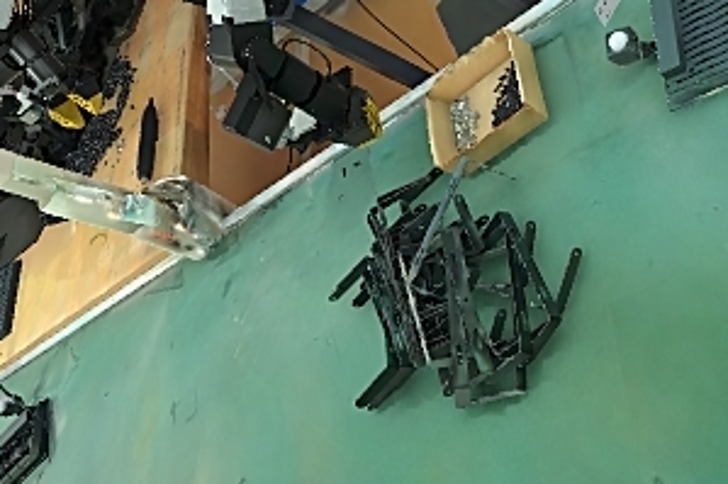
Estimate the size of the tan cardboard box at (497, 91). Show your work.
Actual size ≈ 17.5 cm
Endpoints: (431, 139), (535, 65)
Apparent size = √((535 - 431)² + (139 - 65)²) = 128 px
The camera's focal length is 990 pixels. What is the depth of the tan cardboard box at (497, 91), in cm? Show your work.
Distance from the camera = focal length · actual size / apparent size = 990 · 17.5 / 128 = 135.4 cm
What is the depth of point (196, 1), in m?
1.850
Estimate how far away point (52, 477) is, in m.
1.867
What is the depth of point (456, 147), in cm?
137.2
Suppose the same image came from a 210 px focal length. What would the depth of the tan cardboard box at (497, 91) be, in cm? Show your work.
Distance from the camera = focal length · actual size / apparent size = 210 · 17.5 / 128 = 28.7 cm
